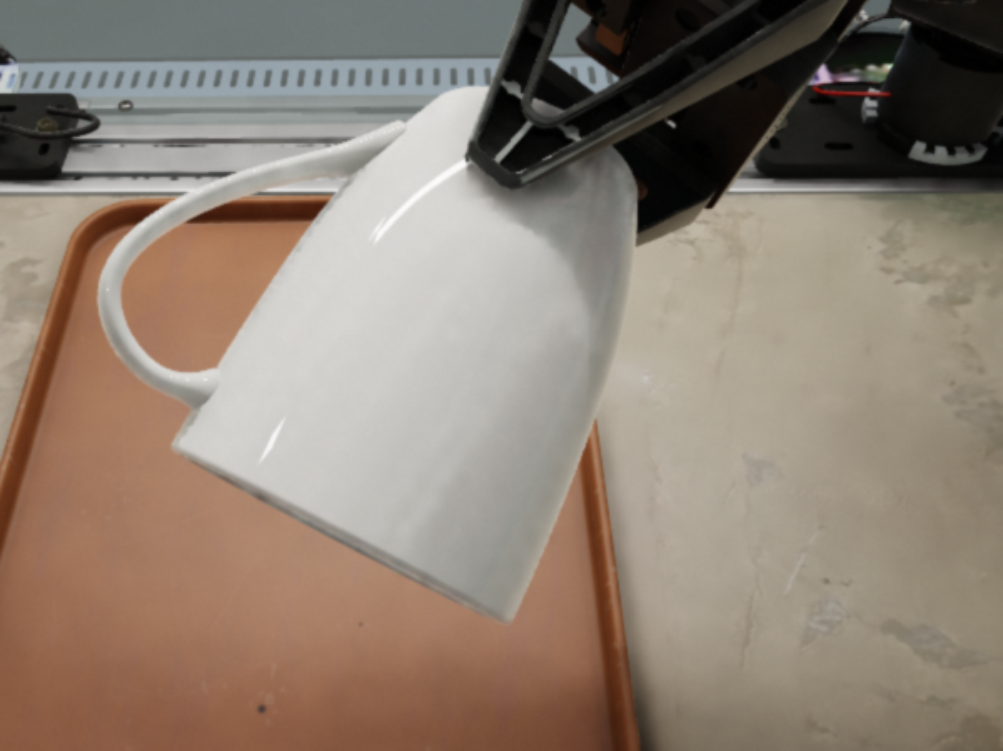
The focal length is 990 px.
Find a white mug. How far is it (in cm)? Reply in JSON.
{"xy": [384, 391], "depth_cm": 18.5}
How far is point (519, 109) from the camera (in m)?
0.201
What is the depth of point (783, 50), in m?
0.198
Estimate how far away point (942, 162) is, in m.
0.543
